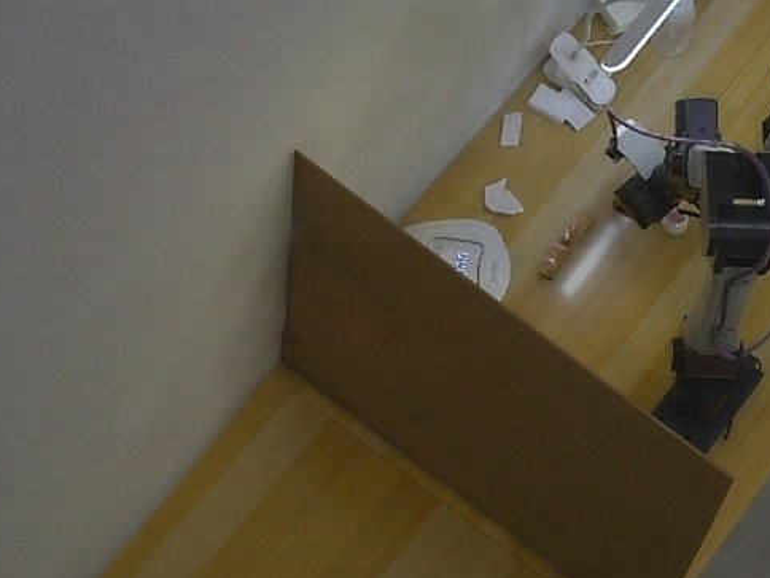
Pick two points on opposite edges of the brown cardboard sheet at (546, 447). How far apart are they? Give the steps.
Physical size: about 59.6 cm
Edge pixels: (288, 254), (693, 558)
Size in pixels = sqrt((693 - 288)^2 + (558 - 254)^2) = 506 px
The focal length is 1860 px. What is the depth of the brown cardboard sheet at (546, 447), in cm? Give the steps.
Distance from the camera = focal length * physical size / size in pixels = 1860 * 59.6 / 506 = 219.1 cm
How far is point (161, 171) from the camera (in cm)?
187.6
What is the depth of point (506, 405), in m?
2.175
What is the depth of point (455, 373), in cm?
221.7
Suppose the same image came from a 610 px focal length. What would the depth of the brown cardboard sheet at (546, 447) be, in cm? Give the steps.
Distance from the camera = focal length * physical size / size in pixels = 610 * 59.6 / 506 = 71.8 cm
